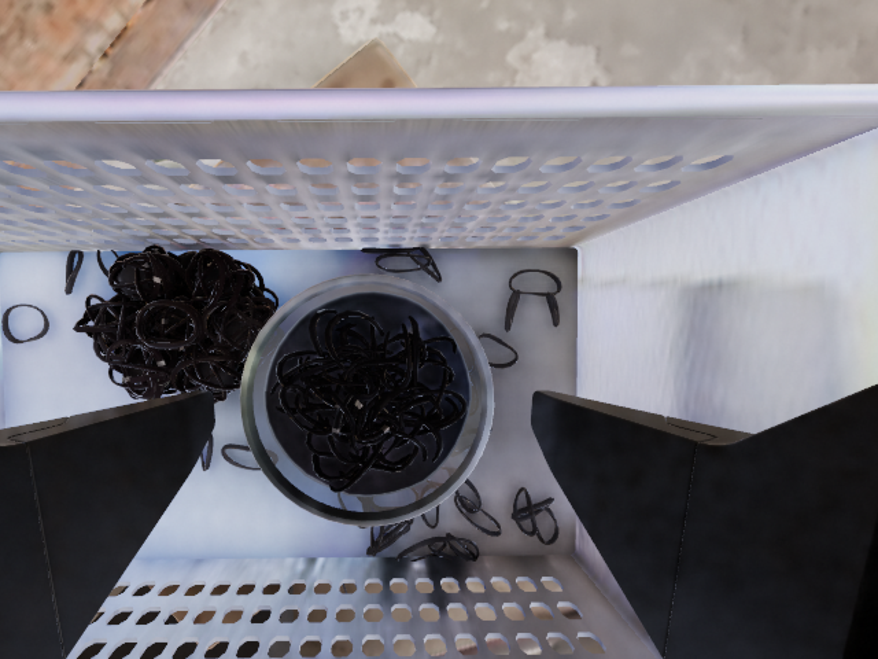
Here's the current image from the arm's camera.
**Question:** How far is the rubber bands near 351,427 from where the picture was taken? No need to be exact. Write numbers in words.
**Answer:** thirteen centimetres

**Question:** Robot, how far forward along the tool axis is the small rubber ring near 169,346 from your fingertips? No need to be exact. Write numbers in words.
**Answer:** four centimetres

**Question:** how far are the fingertips from the spot at pixel 502,512? No need to be exact. Write numbers in words.
**Answer:** eleven centimetres

**Question:** camera to the loose bands near 441,553 distance pls
No need to be exact. Write numbers in words.
**Answer:** eighteen centimetres

**Question:** Is the loose bands near 441,553 left or right of the gripper, and by how much? No need to be exact. Write numbers in words.
**Answer:** right three centimetres

**Question:** Gripper-to-rubber bands near 351,427 alignment offset, please. No need to be exact. Write numbers in words.
**Answer:** left one centimetre and down one centimetre

**Question:** How much lateral travel brings the tool tip in line with the small rubber ring near 169,346? No need to be exact. Write numbers in words.
**Answer:** left eight centimetres

**Question:** wrist view, how much up or down to line the jaws with the loose bands near 441,553? No need to be exact. Write numbers in words.
**Answer:** down nine centimetres

